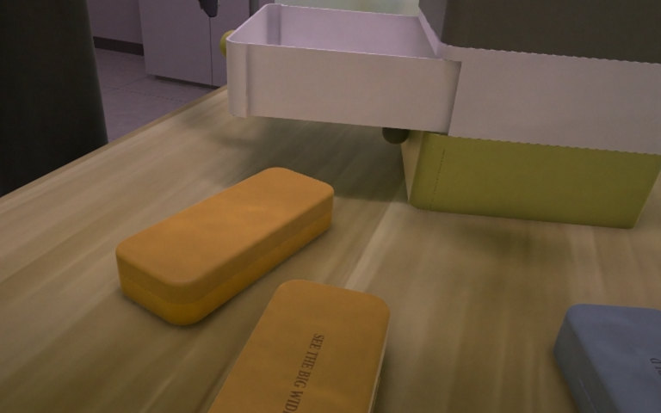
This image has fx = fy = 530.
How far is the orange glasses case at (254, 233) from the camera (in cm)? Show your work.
Physical size: about 16.3 cm
Endpoints: (128, 296), (333, 194)
Size in the image = sqrt((333 - 128)^2 + (296 - 194)^2) = 229 px
Depth = focal length * physical size / size in the image = 530 * 16.3 / 229 = 37.7 cm
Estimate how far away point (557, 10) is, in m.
0.377
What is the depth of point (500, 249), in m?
0.416
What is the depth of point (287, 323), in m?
0.276
